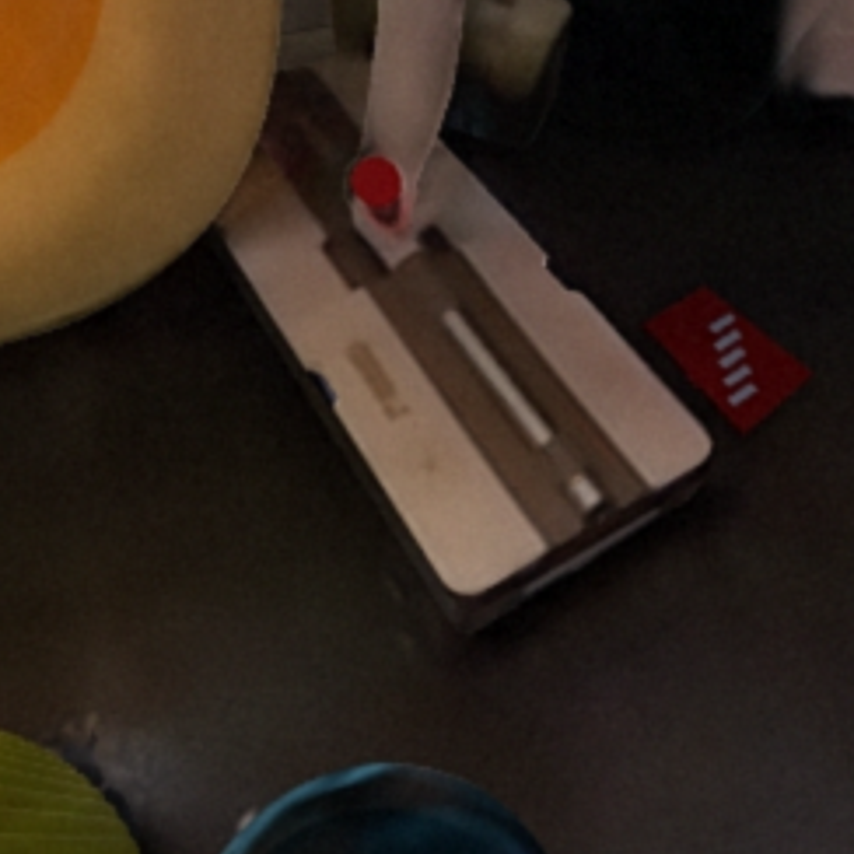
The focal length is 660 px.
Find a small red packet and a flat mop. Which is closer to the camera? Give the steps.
Small red packet: at (712, 327), depth: about 38.5 cm
Flat mop: at (453, 376), depth: about 31.9 cm
Compare the depths: 31.9 < 38.5
Closer: flat mop
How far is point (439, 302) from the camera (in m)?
0.340
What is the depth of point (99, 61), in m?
0.288
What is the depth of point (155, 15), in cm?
25.8
